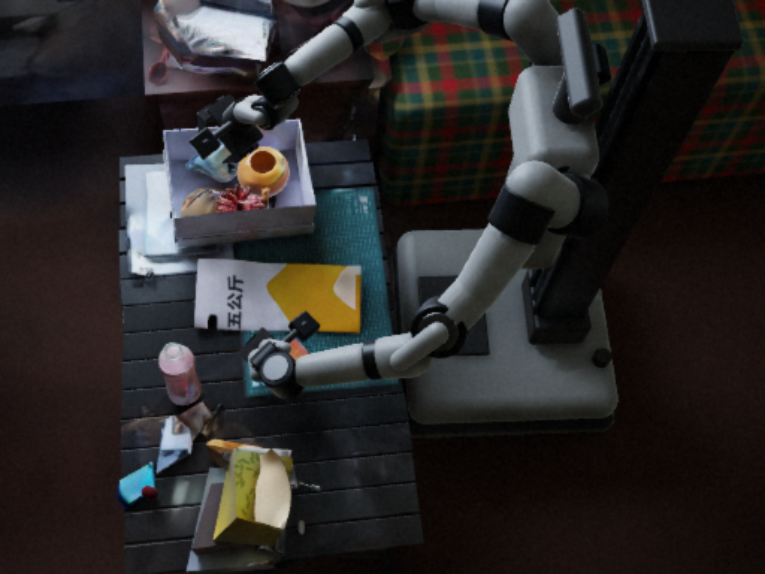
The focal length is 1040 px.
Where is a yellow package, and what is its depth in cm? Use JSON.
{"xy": [260, 480], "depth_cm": 173.3}
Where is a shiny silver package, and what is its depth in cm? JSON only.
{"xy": [256, 38], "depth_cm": 219.8}
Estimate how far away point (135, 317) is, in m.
2.030
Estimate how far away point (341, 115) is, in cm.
247.4
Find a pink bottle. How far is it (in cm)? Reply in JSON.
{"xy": [177, 371], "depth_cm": 180.9}
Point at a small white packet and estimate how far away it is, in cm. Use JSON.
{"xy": [181, 443], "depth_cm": 190.7}
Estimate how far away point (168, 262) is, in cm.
208.1
